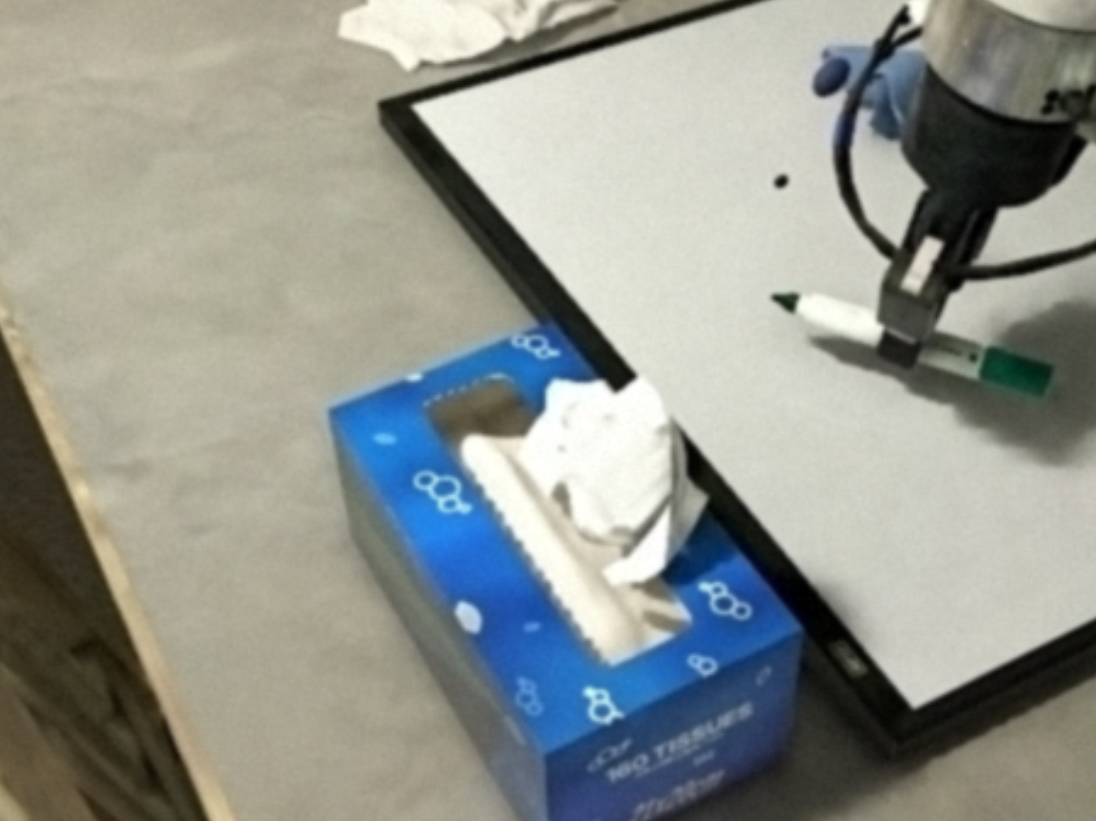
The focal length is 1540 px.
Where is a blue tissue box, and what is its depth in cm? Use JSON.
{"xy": [539, 663], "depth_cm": 62.1}
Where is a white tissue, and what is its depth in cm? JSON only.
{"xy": [632, 486], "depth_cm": 65.3}
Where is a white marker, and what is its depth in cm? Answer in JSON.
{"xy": [860, 325], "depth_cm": 82.0}
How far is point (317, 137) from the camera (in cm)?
104.0
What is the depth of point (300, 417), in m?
0.853
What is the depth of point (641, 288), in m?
0.901
